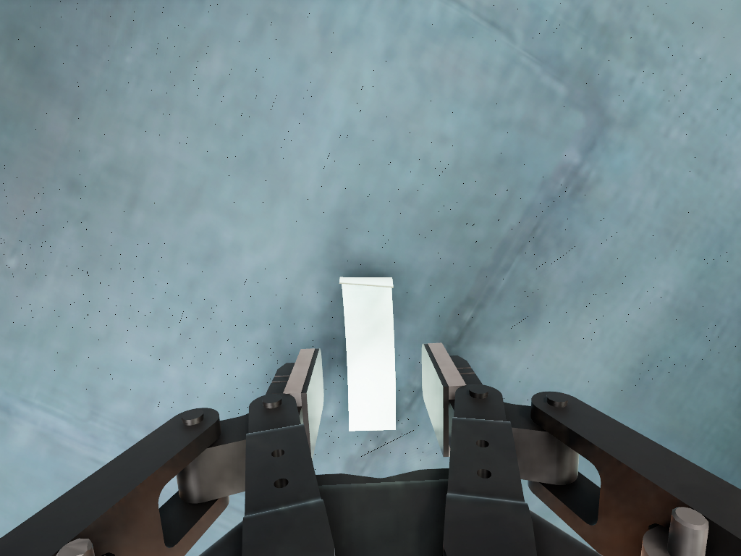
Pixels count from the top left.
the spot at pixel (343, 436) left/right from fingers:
12 mm left
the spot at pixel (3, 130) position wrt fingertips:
129 mm left / 85 mm up / 20 mm forward
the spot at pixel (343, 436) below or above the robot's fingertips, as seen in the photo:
below
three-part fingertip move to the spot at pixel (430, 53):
20 mm right / 111 mm up / 21 mm forward
